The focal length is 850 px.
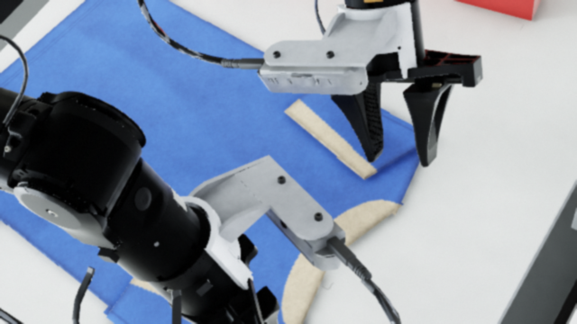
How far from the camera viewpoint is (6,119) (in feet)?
1.50

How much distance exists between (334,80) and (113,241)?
20.6 cm

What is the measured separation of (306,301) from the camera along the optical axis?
0.70 meters

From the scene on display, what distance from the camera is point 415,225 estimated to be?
728 millimetres

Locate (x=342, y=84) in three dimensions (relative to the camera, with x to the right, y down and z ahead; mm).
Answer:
(38, -56, 605)

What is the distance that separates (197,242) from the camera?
0.54 meters

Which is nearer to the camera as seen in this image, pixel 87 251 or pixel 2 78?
pixel 87 251

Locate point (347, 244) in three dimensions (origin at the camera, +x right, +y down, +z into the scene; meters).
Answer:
(0.050, 0.070, 0.723)

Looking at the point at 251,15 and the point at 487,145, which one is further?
the point at 251,15

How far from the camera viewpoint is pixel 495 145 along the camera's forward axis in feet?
2.49

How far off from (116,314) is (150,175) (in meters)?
0.26

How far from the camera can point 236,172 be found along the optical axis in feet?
1.88

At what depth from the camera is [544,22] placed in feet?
2.71

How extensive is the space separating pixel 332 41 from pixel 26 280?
0.36m

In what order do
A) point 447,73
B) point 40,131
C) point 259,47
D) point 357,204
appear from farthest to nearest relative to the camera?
point 259,47
point 357,204
point 447,73
point 40,131

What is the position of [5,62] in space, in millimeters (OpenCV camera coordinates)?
(-301, -106, 902)

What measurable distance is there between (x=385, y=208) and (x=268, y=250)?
0.11 m

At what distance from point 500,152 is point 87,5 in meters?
0.47

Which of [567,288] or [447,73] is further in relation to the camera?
[567,288]

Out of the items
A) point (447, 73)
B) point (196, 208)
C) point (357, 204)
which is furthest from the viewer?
point (357, 204)

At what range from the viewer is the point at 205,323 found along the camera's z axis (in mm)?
562

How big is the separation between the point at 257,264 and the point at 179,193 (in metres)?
0.11

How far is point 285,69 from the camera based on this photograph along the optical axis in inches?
24.46
